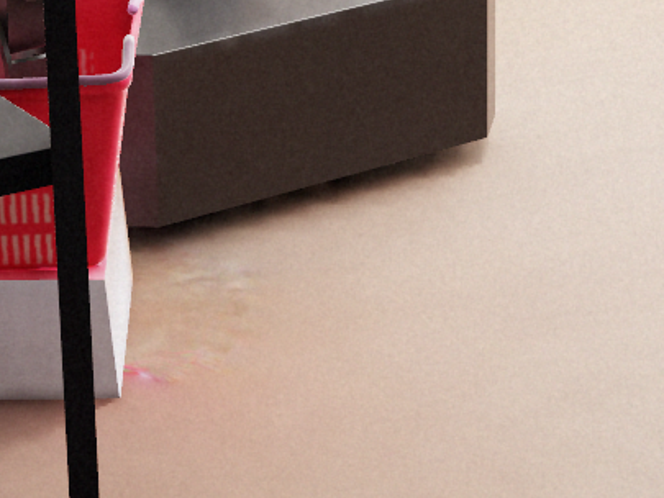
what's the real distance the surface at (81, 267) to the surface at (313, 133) 103 centimetres
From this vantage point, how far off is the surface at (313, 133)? 392 centimetres
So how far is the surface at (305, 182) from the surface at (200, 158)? 16 centimetres
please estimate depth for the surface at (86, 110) 334 centimetres
